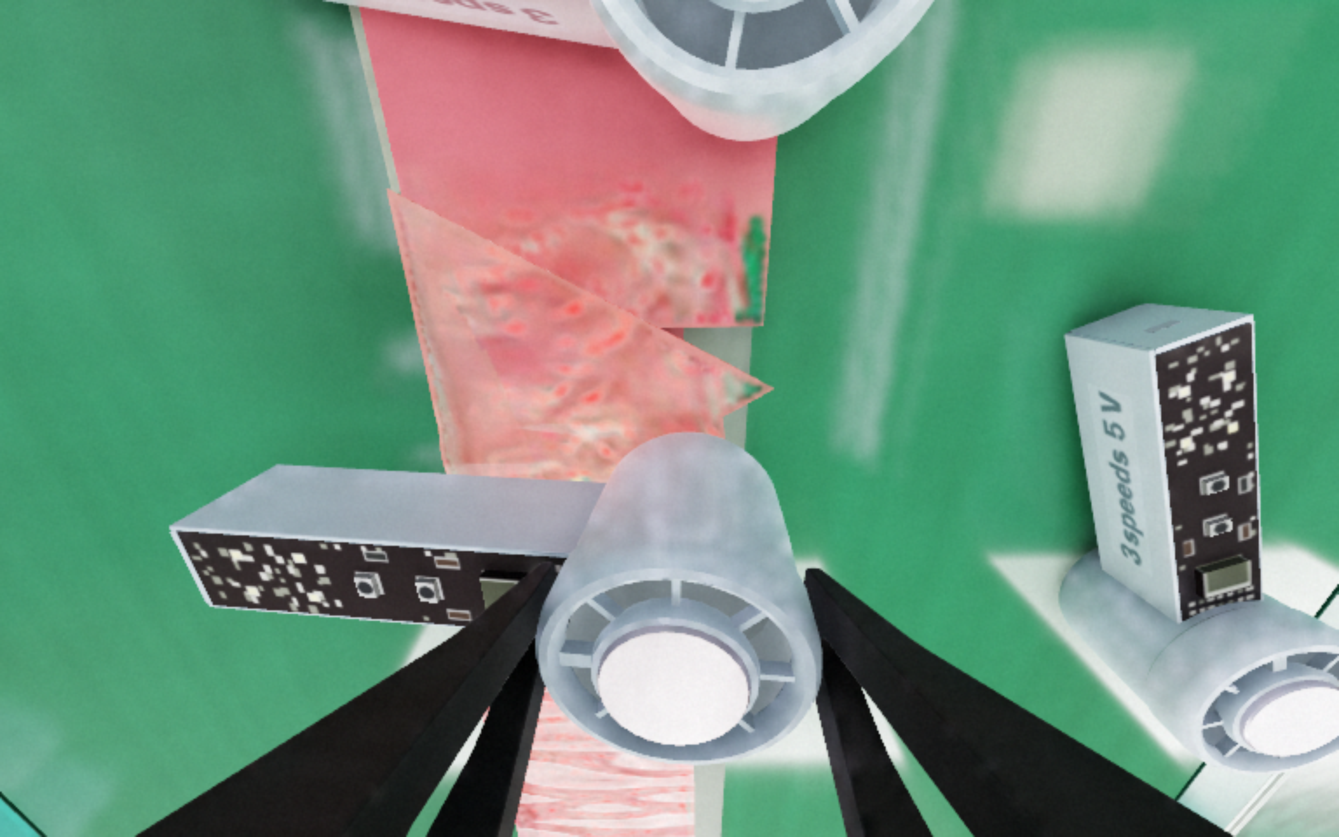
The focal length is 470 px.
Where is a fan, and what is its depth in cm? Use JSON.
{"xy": [1134, 394], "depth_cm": 14.0}
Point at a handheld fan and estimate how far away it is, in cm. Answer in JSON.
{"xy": [659, 551], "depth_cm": 8.3}
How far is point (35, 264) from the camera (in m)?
0.145
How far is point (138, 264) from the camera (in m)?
0.145
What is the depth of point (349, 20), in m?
0.121
